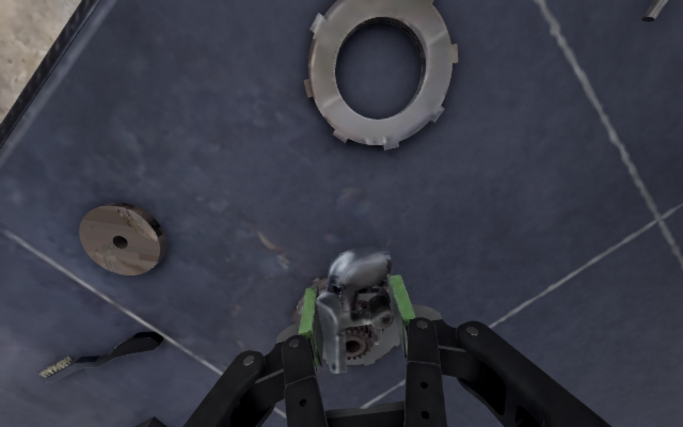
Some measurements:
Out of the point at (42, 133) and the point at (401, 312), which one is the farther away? point at (42, 133)
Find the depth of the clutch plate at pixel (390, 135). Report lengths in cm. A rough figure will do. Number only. 19
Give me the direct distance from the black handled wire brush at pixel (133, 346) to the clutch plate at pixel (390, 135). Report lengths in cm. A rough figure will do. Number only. 31
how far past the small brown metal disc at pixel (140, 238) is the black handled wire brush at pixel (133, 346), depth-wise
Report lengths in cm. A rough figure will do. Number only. 4
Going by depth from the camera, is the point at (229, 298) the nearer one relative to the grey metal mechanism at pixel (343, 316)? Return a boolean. False
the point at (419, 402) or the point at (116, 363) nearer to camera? point at (419, 402)
